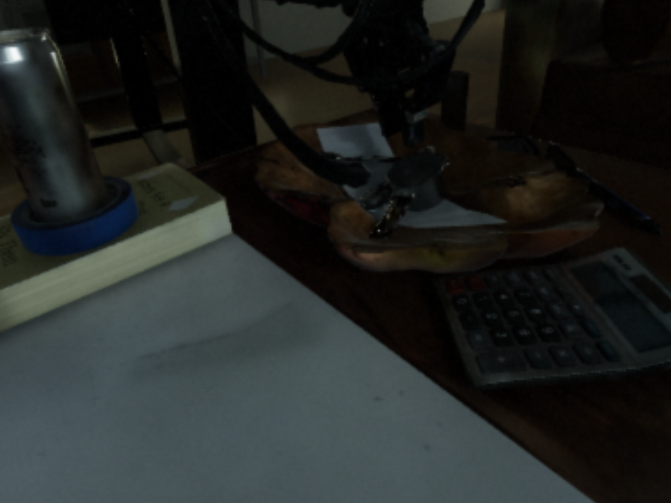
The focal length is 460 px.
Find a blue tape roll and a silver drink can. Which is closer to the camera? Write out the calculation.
Blue tape roll: pixel (96, 228), depth ≈ 36.3 cm
Silver drink can: pixel (18, 93), depth ≈ 31.0 cm
Compare the depths: 31.0 < 36.3
Answer: silver drink can
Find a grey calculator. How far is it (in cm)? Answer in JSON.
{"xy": [523, 339], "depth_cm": 27.6}
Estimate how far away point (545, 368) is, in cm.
25.9
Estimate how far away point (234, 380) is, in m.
0.285
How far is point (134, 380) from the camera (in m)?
0.291
